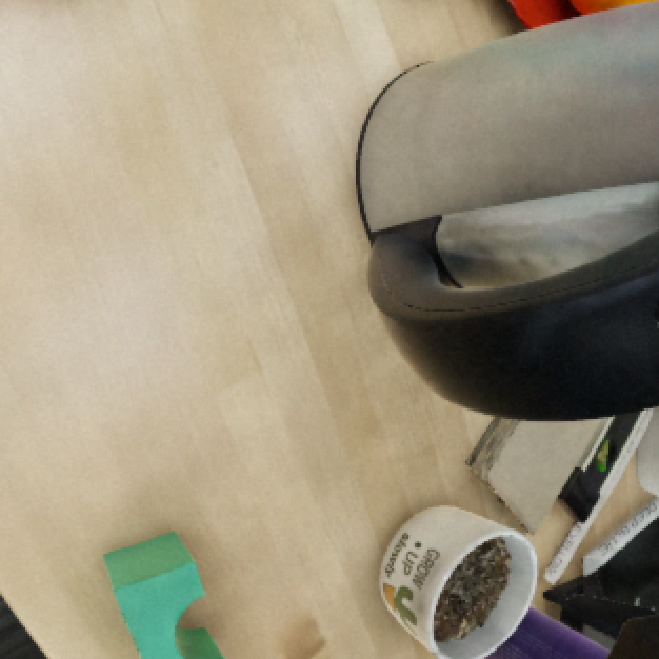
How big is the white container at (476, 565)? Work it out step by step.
Actual size ≈ 7.6 cm
Opposite edges: (407, 629), (508, 528)
Size in the image = √((508 − 407)² + (629 − 528)²) = 143 px
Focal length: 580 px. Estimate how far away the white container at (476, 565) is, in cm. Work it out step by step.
Depth = focal length × actual size ÷ size in the image = 580 × 7.6 ÷ 143 = 30.8 cm
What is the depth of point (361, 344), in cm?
29.2
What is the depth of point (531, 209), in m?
0.187
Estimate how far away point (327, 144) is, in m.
0.261
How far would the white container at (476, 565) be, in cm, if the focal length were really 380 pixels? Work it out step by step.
Depth = focal length × actual size ÷ size in the image = 380 × 7.6 ÷ 143 = 20.2 cm
